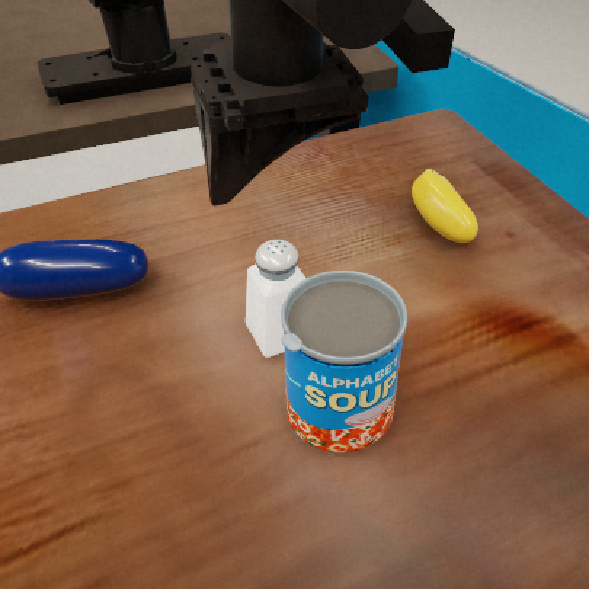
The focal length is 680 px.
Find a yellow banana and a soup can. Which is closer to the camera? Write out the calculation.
Yellow banana: pixel (439, 199), depth ≈ 53.4 cm
Soup can: pixel (367, 325), depth ≈ 36.4 cm
Depths: 36.4 < 53.4
Closer to the camera: soup can
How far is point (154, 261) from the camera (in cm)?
51.9
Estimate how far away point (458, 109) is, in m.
0.729
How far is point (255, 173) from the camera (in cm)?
47.5
